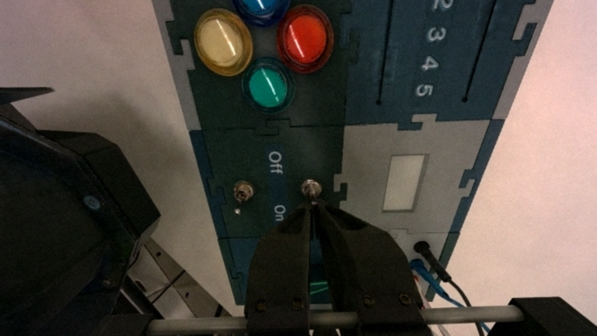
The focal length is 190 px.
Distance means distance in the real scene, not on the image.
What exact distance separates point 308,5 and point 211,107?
0.083 meters

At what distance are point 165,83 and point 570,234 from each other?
0.568m

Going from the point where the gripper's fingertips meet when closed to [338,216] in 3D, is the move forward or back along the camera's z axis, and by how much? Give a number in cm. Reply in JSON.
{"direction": "back", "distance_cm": 3.2}

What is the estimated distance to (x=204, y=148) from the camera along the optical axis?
0.455ft

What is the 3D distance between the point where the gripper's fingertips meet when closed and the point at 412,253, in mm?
117

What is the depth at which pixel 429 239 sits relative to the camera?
173mm

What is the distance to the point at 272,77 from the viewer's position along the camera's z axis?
0.362ft

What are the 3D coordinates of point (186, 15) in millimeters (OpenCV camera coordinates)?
(-63, -86, 107)

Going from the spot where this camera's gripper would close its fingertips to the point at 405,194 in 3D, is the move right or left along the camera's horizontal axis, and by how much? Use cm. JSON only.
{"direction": "right", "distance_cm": 7.8}

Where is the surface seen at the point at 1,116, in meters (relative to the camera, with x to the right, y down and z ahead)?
(-0.174, -0.030, 0.110)

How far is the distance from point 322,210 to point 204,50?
115 mm

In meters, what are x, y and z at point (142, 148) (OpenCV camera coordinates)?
(-0.186, -0.023, 0.224)

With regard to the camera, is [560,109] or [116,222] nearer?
[116,222]

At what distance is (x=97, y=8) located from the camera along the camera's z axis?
0.558 ft

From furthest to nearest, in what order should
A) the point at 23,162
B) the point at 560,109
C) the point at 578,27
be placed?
the point at 560,109, the point at 578,27, the point at 23,162

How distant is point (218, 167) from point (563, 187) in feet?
1.361

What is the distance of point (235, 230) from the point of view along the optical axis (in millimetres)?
170

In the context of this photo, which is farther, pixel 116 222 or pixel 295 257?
pixel 116 222

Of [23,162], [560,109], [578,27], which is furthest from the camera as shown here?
[560,109]

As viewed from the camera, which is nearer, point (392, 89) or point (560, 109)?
point (392, 89)

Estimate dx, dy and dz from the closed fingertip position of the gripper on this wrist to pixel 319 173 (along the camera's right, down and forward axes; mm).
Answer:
(6, -26, 2)

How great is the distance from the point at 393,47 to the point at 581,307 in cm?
60.7

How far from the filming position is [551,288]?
0.322 m

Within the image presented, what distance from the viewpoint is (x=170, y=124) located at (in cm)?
21.2

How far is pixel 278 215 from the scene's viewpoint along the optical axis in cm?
16.3

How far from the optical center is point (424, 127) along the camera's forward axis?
13.1cm

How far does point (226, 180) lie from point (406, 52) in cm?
15.0
